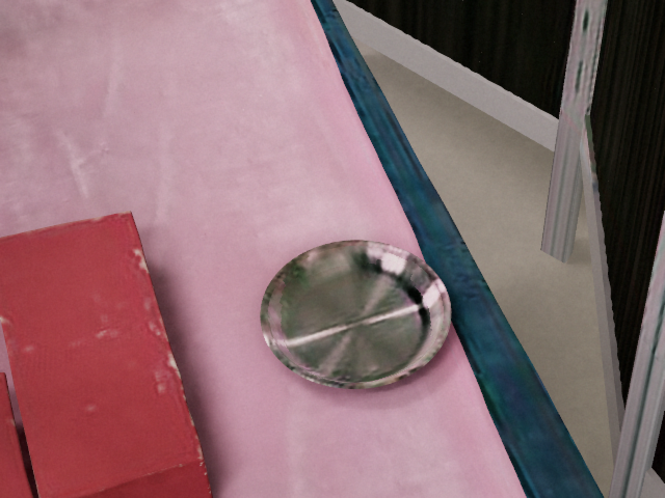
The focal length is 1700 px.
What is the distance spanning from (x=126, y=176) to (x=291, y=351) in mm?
227

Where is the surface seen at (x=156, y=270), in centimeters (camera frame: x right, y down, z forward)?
(-13.4, 1.6, 129.8)

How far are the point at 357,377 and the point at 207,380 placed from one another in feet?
0.357

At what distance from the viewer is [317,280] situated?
1285mm

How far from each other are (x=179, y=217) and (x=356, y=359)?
199 mm

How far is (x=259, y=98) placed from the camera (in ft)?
4.664

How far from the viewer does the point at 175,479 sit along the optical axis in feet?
3.692

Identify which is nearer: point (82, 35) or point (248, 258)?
point (248, 258)

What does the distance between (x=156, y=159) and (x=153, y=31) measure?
6.15 inches

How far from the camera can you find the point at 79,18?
149.3 centimetres

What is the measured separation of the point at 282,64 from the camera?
4.750 ft

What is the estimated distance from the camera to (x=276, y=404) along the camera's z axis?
1.212 meters

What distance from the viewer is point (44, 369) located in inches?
46.07

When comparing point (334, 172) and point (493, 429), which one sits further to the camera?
point (334, 172)

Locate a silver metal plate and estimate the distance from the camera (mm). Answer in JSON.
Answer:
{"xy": [387, 316], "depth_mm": 1262}

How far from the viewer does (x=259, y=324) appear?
1261mm

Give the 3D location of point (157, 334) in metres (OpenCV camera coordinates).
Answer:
(-0.122, 0.060, 1.189)

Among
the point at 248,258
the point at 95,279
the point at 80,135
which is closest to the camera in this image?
the point at 95,279
